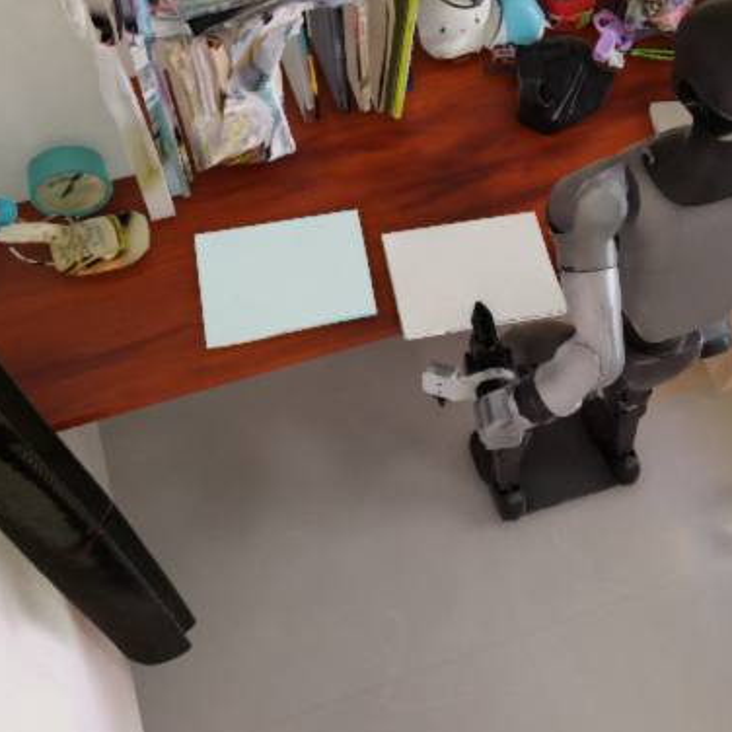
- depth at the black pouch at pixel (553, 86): 1.53 m
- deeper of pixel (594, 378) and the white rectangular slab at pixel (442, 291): the white rectangular slab at pixel (442, 291)
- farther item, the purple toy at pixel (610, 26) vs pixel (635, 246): the purple toy at pixel (610, 26)
